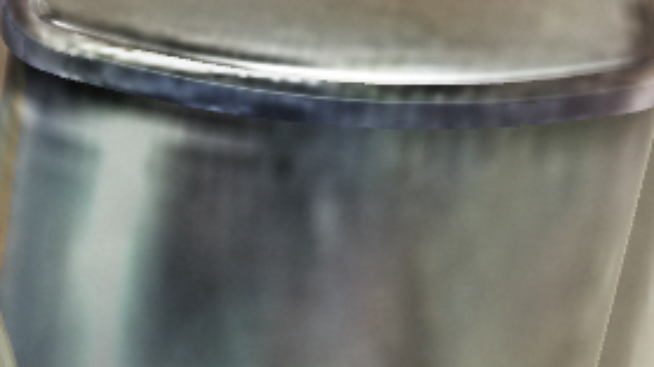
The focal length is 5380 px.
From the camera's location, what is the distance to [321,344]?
207.7cm

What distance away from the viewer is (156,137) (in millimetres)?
2004

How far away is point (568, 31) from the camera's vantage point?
2.015m

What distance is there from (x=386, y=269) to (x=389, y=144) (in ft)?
0.221

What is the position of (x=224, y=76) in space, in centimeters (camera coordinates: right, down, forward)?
(-3.8, -3.9, 197.9)

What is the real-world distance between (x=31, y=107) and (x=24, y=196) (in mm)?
47

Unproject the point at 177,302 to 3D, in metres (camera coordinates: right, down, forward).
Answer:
(-0.057, 0.046, 2.063)

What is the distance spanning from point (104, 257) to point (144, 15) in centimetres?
11.1

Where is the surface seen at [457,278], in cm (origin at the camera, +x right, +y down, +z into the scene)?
(5.0, 3.6, 206.1)

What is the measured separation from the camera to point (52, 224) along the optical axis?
204.7cm

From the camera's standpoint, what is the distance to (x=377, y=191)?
2020 millimetres

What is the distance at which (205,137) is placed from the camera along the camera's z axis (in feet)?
6.565

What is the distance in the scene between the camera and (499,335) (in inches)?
82.32

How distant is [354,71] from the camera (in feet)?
6.520

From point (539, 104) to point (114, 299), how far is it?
19.1 cm

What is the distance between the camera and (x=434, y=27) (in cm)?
200.7
